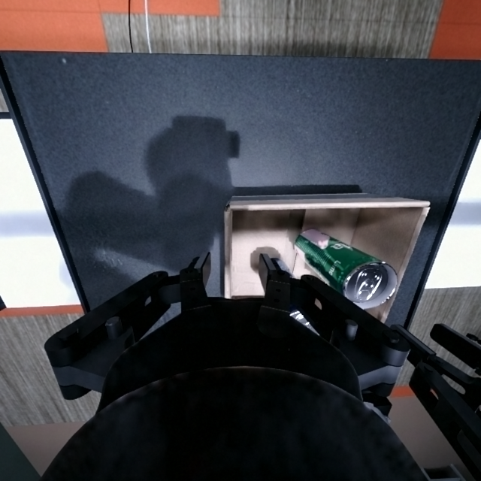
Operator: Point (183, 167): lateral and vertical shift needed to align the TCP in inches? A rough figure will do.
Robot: Move the gripper 3 inches to the left and 4 inches up.
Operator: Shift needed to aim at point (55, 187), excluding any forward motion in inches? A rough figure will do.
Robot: Slide 10 inches to the left and 3 inches up.
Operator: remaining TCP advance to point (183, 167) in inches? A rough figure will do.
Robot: 5 inches from the fingertips.
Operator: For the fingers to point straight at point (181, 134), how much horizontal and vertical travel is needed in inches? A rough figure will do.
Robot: Translate 3 inches to the left and 6 inches up.
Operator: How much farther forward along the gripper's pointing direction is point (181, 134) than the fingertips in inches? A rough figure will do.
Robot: I'd say 5 inches.
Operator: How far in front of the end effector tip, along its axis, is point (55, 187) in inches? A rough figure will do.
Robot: Looks like 5 inches.
